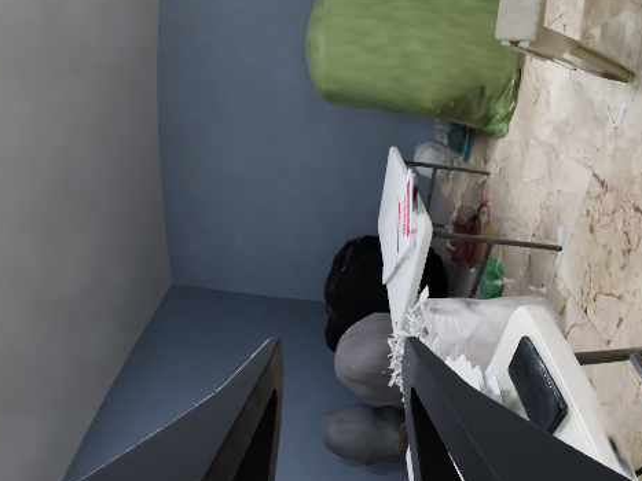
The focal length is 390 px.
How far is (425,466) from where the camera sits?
0.272ft

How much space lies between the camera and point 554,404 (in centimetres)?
41.9

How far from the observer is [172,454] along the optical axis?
1.99 inches

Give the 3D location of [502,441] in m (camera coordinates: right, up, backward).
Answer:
(0.028, -0.032, -0.051)

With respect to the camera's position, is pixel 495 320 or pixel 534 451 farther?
pixel 495 320

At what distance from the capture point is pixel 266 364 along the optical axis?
0.286 ft

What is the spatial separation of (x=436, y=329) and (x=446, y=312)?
0.091m

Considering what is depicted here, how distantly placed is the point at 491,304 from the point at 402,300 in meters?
0.385

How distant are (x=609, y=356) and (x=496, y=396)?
0.816 ft

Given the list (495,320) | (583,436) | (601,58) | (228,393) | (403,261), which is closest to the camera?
(228,393)

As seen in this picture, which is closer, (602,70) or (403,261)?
(602,70)

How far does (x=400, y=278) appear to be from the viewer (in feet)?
5.605

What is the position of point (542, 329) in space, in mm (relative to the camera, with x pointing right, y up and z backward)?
(344, -140, -526)

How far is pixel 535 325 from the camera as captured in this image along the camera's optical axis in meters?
0.538

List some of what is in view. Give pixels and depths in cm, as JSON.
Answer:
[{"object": "flat boxes", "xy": [400, 241], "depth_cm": 166.4}, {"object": "flat black rectangle", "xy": [534, 384], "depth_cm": 48.3}]

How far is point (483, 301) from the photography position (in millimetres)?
1511

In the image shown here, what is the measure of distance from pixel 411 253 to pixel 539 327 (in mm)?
1013

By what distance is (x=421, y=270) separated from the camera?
1478 mm
